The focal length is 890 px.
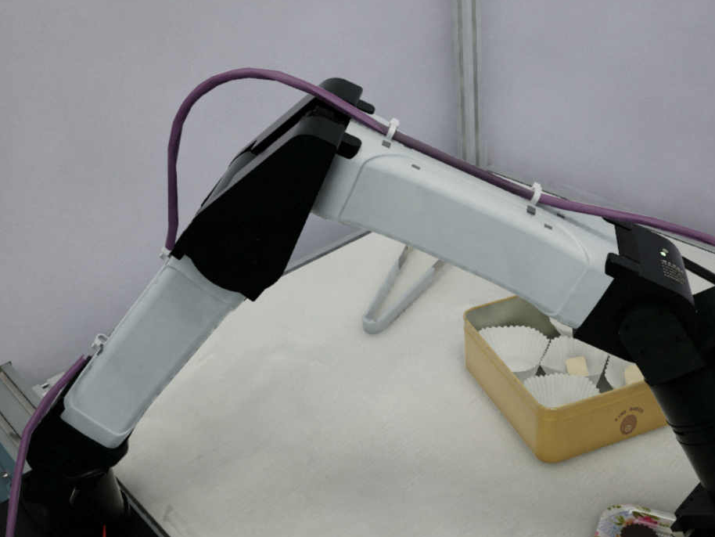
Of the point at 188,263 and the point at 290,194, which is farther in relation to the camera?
the point at 188,263

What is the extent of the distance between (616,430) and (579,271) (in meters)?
0.328

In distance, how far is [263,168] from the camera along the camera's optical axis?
1.661 feet

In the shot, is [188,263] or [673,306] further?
[188,263]

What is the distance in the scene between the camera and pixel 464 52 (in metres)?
1.279

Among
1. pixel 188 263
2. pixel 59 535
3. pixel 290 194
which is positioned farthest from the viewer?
pixel 59 535

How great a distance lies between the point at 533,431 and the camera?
31.20 inches

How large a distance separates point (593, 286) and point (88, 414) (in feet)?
1.233

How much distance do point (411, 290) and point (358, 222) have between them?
1.640ft

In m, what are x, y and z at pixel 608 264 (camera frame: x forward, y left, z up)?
(0.517, -0.146, 0.002)

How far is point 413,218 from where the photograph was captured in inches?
20.84

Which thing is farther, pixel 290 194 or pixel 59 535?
pixel 59 535

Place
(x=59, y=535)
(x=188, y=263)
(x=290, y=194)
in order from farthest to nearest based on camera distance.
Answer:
(x=59, y=535)
(x=188, y=263)
(x=290, y=194)

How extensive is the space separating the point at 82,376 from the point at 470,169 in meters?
0.330

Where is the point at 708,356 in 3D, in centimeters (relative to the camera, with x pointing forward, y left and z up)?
(55.8, -22.1, -5.5)

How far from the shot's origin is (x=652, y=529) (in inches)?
27.55

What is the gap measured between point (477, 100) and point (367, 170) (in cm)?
85.4

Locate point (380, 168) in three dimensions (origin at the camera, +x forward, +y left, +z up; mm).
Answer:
(512, -13, 58)

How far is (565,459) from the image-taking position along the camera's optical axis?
31.27 inches

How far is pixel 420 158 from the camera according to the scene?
526 millimetres

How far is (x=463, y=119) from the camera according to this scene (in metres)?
1.347

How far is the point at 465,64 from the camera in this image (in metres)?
1.288

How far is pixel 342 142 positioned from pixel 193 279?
144 millimetres
